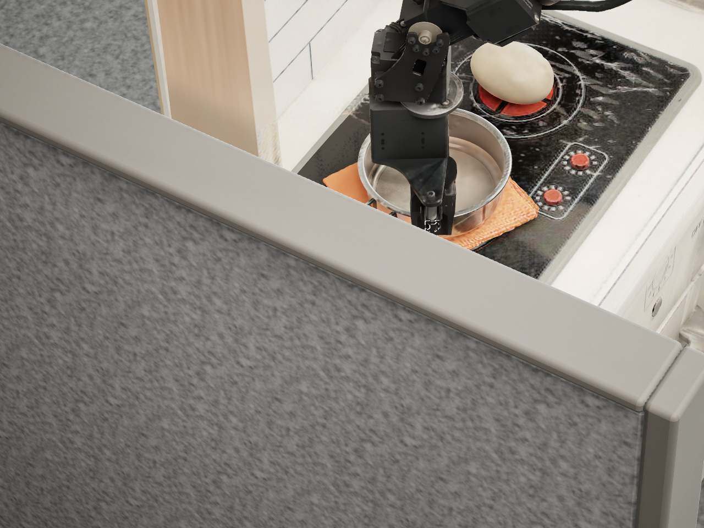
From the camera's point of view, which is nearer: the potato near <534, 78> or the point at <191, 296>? Looks like the point at <191, 296>.
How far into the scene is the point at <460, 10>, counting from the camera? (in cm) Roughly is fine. I'd say 132cm.
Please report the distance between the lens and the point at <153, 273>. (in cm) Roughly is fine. About 128cm from the camera.
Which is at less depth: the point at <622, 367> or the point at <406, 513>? That's the point at <622, 367>.
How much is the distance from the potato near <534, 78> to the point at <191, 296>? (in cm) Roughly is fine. It comes to 38cm.
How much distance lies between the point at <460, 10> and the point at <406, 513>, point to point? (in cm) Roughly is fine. Approximately 28cm.
